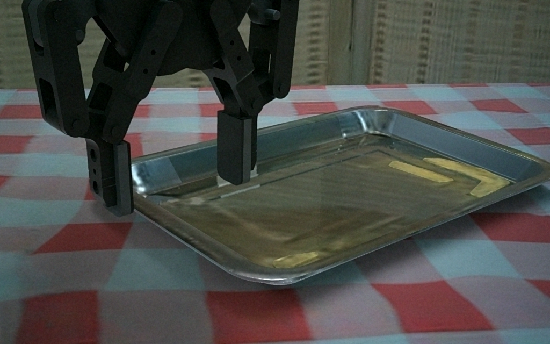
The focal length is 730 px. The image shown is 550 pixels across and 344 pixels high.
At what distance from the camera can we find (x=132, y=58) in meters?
0.324

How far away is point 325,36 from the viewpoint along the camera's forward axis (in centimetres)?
90.9

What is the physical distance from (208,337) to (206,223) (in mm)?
111

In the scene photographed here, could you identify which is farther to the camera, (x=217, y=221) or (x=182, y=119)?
(x=182, y=119)

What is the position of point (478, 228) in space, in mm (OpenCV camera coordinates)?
(118, 33, 423)

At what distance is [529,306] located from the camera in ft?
1.133

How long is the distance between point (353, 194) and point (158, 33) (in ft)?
0.616

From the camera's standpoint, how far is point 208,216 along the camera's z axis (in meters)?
0.429

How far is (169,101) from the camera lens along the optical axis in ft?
2.162

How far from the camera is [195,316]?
13.11 inches

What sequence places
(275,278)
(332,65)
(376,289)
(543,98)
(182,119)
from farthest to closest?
(332,65)
(543,98)
(182,119)
(376,289)
(275,278)

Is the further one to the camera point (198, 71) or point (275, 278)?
point (198, 71)

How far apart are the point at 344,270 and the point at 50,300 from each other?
145mm

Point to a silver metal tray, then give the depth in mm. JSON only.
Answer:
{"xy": [291, 220], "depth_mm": 424}

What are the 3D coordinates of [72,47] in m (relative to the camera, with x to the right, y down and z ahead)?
(-0.085, -0.052, 0.306)

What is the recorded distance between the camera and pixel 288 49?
38.1cm

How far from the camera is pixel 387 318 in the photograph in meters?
0.334

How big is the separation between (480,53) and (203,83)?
14.28 inches
